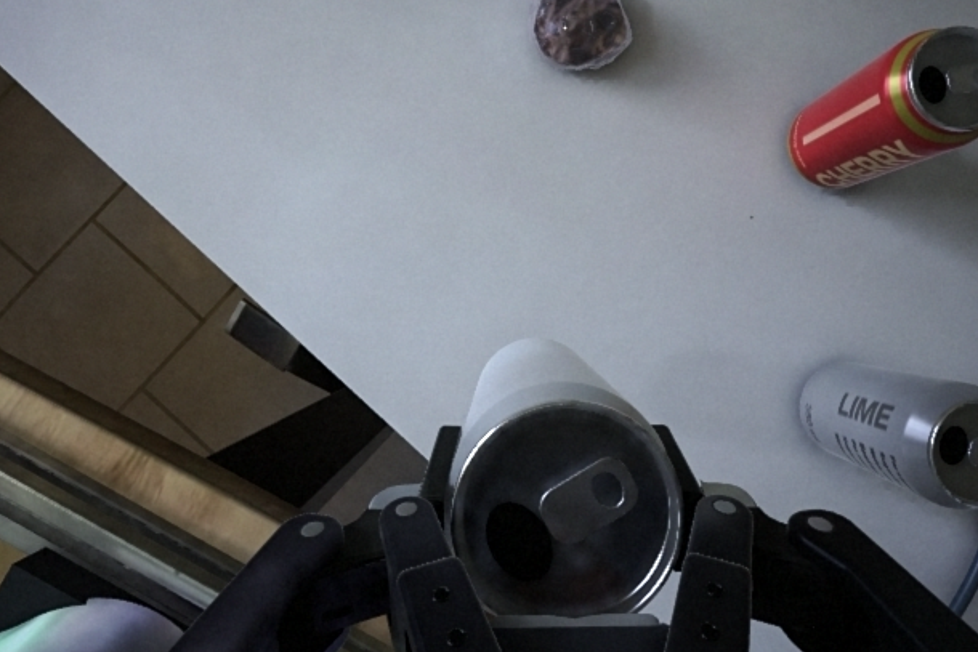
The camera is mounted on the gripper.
Q1. What's the planar correction from the current tool axis to the red soda can at 893,92?
[a] 0.184 metres left and 0.118 metres down
[b] 0.184 metres right and 0.118 metres up
[c] 0.184 metres right and 0.118 metres down
[d] 0.184 metres left and 0.118 metres up
A1. b

Q2. how much further does the gripper need to advance to be level with the red soda can at 893,92
[a] 0.148 metres
[b] 0.021 metres
[c] 0.077 metres
[d] 0.041 metres
A2. a

